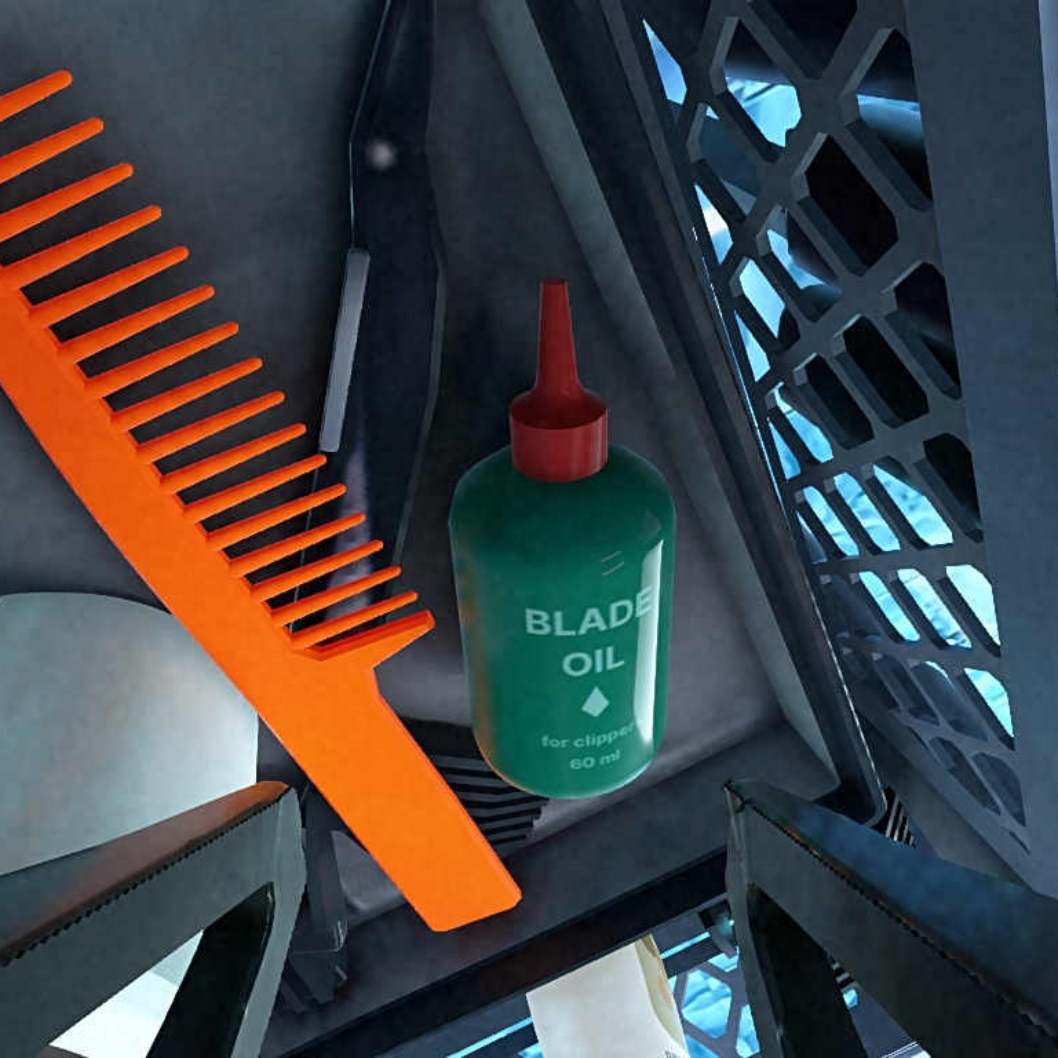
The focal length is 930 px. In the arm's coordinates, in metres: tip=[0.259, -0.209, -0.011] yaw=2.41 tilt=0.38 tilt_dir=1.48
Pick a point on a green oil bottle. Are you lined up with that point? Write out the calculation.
Green oil bottle: pixel (580, 677)
Going straight down, the gripper lands at: (426, 484)
Gap right in the picture ≈ 0.021 m
Gap up in the picture ≈ -0.019 m
Picture right, in the arm's axes = (cos(yaw), sin(yaw)) = (cos(2.41), sin(2.41)) = (-0.744, 0.668)
Picture up, in the arm's axes = (-sin(yaw), cos(yaw)) = (-0.668, -0.744)
Move = gap right × picture right + gap up × picture up = 0.021 × (-0.744, 0.668) + (-0.019) × (-0.668, -0.744) = (-0.003, 0.028) m
New position = tip + move = (0.259, -0.209) + (-0.003, 0.028) = (0.256, -0.181) m
Distance to move = √((-0.003)² + 0.028²) = 0.028 m
Lined up (within 0.02 m)? 0.028 ≥ 0.02, so no
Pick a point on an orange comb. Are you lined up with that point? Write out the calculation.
Orange comb: pixel (383, 801)
Going straight down, the gripper lands at: (426, 484)
Gap right in the picture ≈ -0.017 m
Gap up in the picture ≈ -0.070 m
Picture right, in the arm's axes = (cos(yaw), sin(yaw)) = (cos(2.41), sin(2.41)) = (-0.744, 0.668)
Picture up, in the arm's axes = (-sin(yaw), cos(yaw)) = (-0.668, -0.744)
Move = gap right × picture right + gap up × picture up = -0.017 × (-0.744, 0.668) + (-0.070) × (-0.668, -0.744) = (0.059, 0.041) m
New position = tip + move = (0.259, -0.209) + (0.059, 0.041) = (0.318, -0.168) m
Distance to move = √(0.059² + 0.041²) = 0.072 m
Lined up (within 0.02 m)? 0.072 ≥ 0.02, so no
